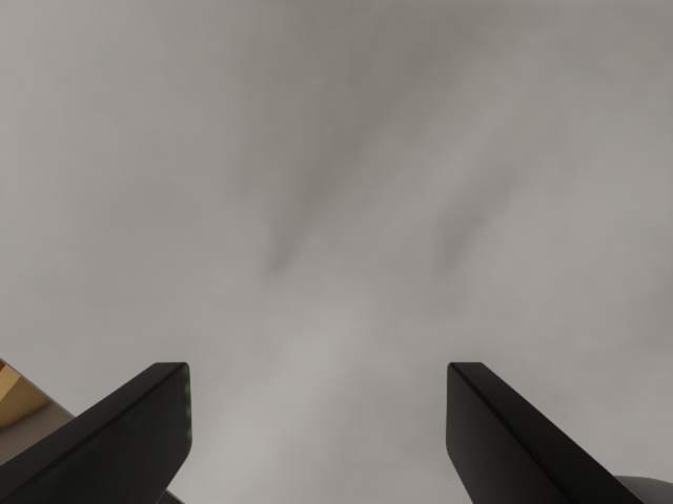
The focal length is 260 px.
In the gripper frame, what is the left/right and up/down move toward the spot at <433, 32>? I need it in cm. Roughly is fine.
4 centimeters to the right, 12 centimeters up
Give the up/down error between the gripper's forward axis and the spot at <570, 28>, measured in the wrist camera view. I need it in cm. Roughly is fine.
12 centimeters up
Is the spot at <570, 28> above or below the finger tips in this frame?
Above
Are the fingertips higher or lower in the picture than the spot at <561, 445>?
Higher
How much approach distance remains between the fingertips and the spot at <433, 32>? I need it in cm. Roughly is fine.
Approx. 4 centimeters
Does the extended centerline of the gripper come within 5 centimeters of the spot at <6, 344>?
No
